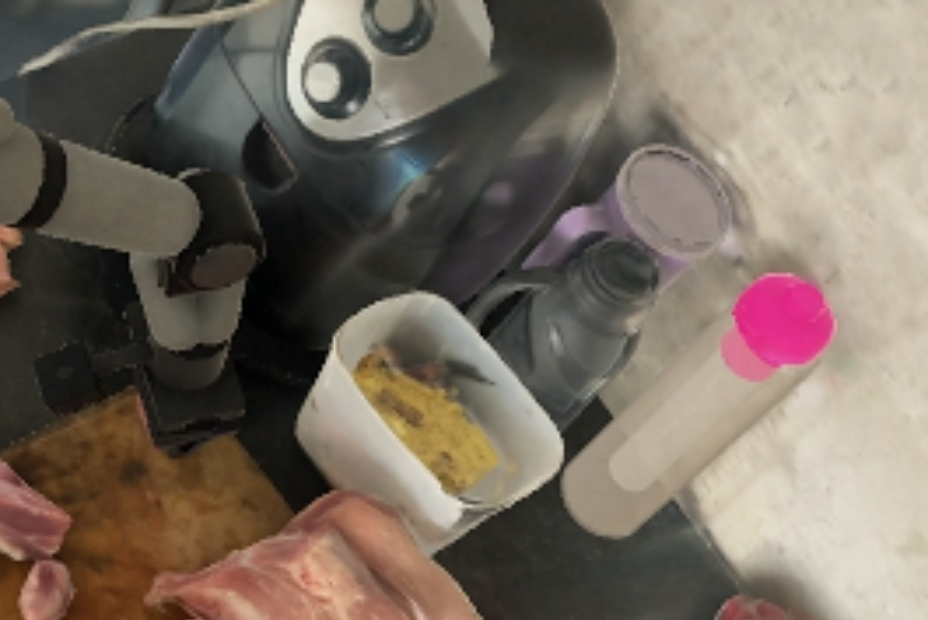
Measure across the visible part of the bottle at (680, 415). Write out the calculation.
Real span: about 7.4 cm
Opposite edges: (651, 385), (718, 455)
Apparent span = sqrt((718 - 651)^2 + (455 - 385)^2) = 97 px
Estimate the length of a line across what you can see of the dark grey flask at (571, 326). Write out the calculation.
Real span: about 11.3 cm
Opposite edges: (514, 269), (619, 374)
Apparent span = sqrt((619 - 514)^2 + (374 - 269)^2) = 148 px
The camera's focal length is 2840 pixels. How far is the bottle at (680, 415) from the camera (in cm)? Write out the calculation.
Distance = focal length * real span / apparent span = 2840 * 7.4 / 97 = 216.7 cm
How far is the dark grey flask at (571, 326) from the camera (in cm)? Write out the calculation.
Distance = focal length * real span / apparent span = 2840 * 11.3 / 148 = 216.8 cm
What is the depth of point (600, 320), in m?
2.12
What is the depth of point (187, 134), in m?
2.22
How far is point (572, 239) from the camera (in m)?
2.18
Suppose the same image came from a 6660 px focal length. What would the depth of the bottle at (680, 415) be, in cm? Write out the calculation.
Distance = focal length * real span / apparent span = 6660 * 7.4 / 97 = 508.1 cm
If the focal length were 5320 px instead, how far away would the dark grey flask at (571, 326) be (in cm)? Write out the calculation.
Distance = focal length * real span / apparent span = 5320 * 11.3 / 148 = 406.2 cm
